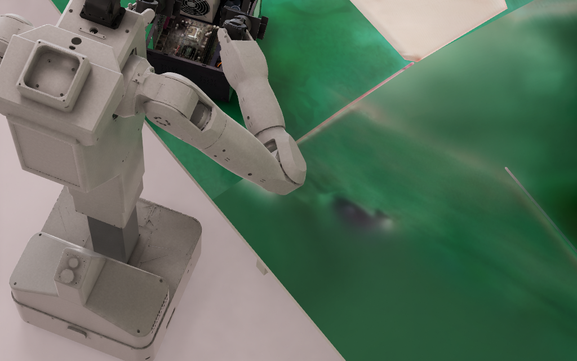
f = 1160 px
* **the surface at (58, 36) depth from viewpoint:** 267cm
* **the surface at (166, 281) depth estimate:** 372cm
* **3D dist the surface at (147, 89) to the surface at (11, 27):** 38cm
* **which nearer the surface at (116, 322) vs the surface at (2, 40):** The surface at (2, 40)
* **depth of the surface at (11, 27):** 284cm
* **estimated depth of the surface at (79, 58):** 259cm
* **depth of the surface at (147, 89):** 279cm
